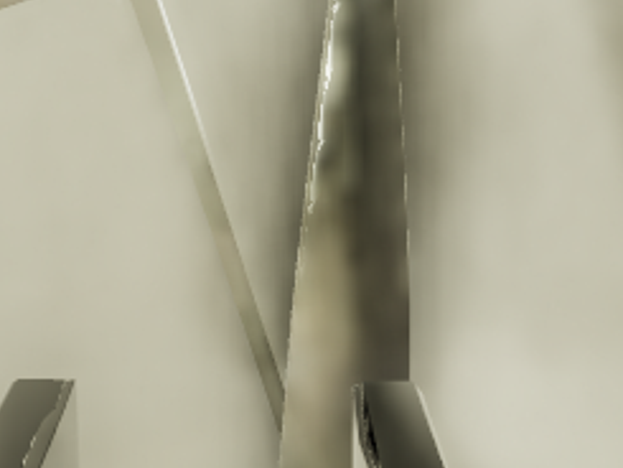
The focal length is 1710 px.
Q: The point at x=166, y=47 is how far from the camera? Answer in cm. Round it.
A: It's about 22 cm away.
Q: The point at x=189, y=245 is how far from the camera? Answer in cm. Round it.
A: It's about 22 cm away.
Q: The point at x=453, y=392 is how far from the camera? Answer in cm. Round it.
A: It's about 23 cm away.
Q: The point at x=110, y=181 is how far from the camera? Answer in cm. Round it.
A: It's about 22 cm away.
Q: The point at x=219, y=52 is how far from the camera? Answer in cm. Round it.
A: It's about 22 cm away.
